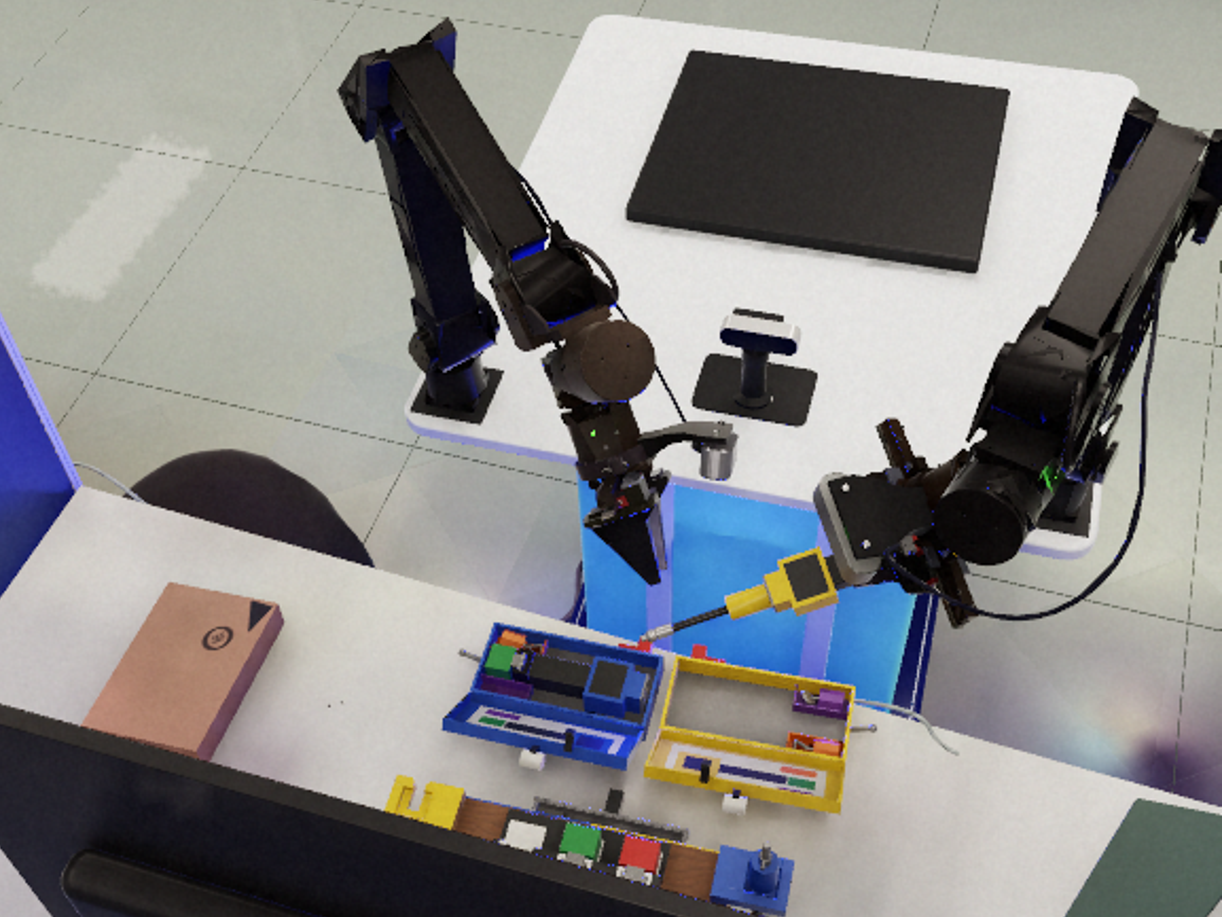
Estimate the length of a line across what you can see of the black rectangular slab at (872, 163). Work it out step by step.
Physical size ≈ 39.8 cm
Edges: (657, 130), (994, 182)
Apparent size = sqrt((994 - 657)^2 + (182 - 130)^2) = 341 px
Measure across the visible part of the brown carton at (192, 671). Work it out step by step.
Physical size ≈ 11.6 cm
Edges: (133, 639), (243, 699)
Apparent size = sqrt((243 - 133)^2 + (699 - 639)^2) = 125 px
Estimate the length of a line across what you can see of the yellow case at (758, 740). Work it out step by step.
Physical size ≈ 16.2 cm
Edges: (663, 714), (844, 764)
Apparent size = sqrt((844 - 663)^2 + (764 - 714)^2) = 188 px
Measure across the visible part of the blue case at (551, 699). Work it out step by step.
Physical size ≈ 16.1 cm
Edges: (469, 690), (652, 712)
Apparent size = sqrt((652 - 469)^2 + (712 - 690)^2) = 184 px
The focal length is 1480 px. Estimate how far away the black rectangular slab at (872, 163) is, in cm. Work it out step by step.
Distance from the camera = focal length * physical size / apparent size = 1480 * 39.8 / 341 = 172.7 cm
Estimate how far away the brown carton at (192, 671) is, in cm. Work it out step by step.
Distance from the camera = focal length * physical size / apparent size = 1480 * 11.6 / 125 = 137.3 cm
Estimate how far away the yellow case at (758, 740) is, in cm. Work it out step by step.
Distance from the camera = focal length * physical size / apparent size = 1480 * 16.2 / 188 = 127.5 cm
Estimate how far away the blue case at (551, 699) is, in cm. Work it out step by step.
Distance from the camera = focal length * physical size / apparent size = 1480 * 16.1 / 184 = 129.5 cm
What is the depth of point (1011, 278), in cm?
162.4
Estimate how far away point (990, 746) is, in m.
1.267
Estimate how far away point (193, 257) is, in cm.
286.8
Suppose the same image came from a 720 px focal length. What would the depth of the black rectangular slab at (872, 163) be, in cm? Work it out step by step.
Distance from the camera = focal length * physical size / apparent size = 720 * 39.8 / 341 = 84.0 cm
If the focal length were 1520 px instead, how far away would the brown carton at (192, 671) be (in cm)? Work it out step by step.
Distance from the camera = focal length * physical size / apparent size = 1520 * 11.6 / 125 = 141.1 cm
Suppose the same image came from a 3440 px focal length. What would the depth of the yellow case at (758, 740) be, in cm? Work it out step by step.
Distance from the camera = focal length * physical size / apparent size = 3440 * 16.2 / 188 = 296.4 cm
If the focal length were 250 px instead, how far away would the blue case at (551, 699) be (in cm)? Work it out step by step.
Distance from the camera = focal length * physical size / apparent size = 250 * 16.1 / 184 = 21.9 cm
